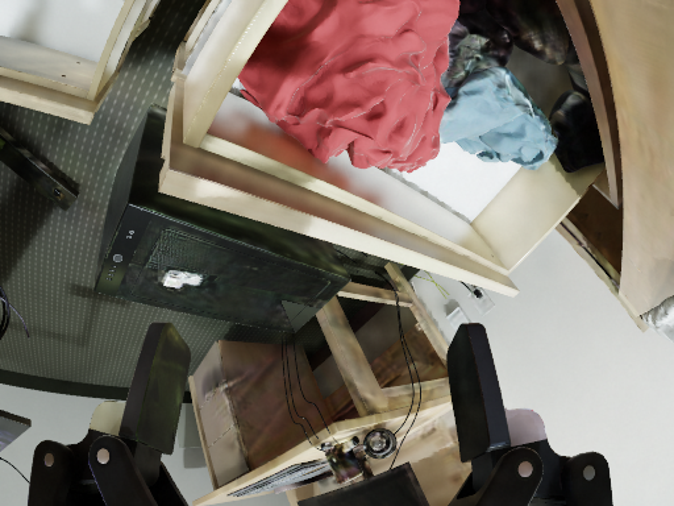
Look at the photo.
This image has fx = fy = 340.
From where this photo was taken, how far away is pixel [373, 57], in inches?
Approximately 8.8 in.
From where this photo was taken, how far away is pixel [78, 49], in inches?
Approximately 14.1 in.
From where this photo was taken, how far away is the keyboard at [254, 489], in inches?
Approximately 40.1 in.
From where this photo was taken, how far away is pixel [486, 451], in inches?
Approximately 2.6 in.
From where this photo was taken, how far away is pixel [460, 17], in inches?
Approximately 11.5 in.
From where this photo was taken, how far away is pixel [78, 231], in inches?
Approximately 35.0 in.
